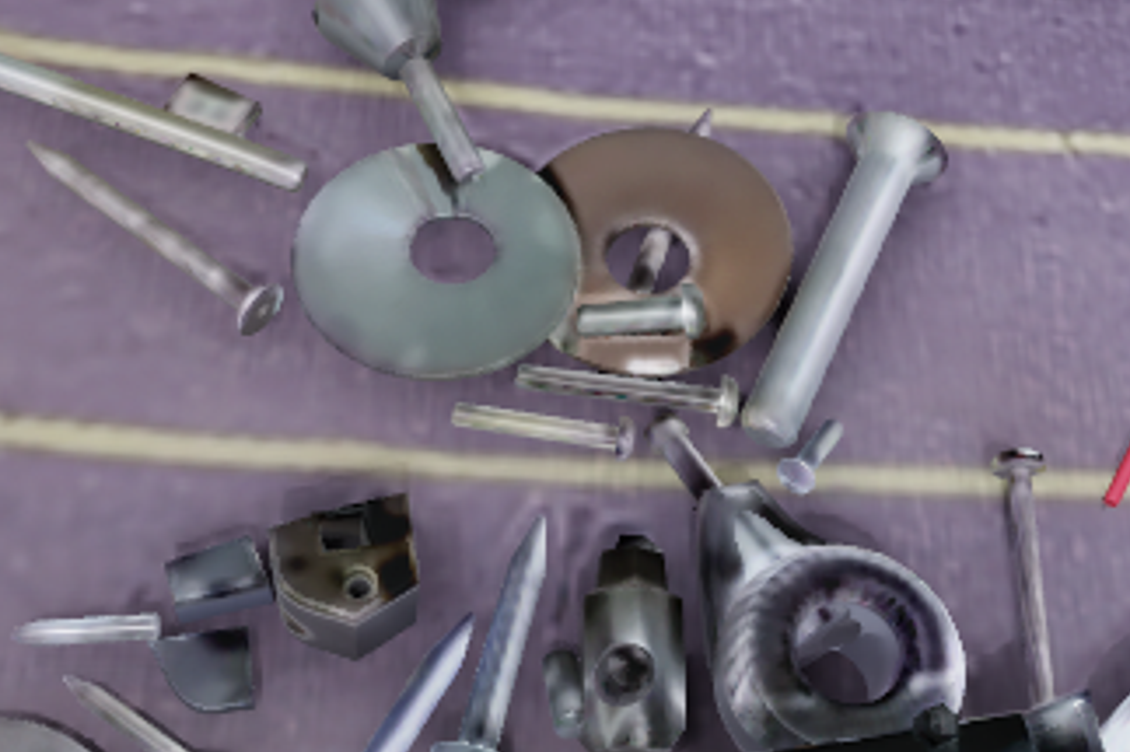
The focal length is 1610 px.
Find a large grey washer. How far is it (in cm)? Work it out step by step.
Pixel: (383, 194)
Endpoints: (291, 262), (579, 262)
Apparent size = 579 - 291 = 288 px
Real size ≈ 2.9 cm
Distance from the camera = focal length × real size / apparent size = 1610 × 2.9 / 288 = 16.2 cm
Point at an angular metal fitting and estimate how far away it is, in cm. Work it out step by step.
Pixel: (362, 592)
Endpoints: (276, 593), (418, 570)
Apparent size = √((418 - 276)² + (593 - 570)²) = 144 px
Real size ≈ 1.2 cm
Distance from the camera = focal length × real size / apparent size = 1610 × 1.2 / 144 = 13.4 cm
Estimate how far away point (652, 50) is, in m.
0.182
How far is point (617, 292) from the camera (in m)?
0.162
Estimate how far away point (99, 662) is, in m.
0.142
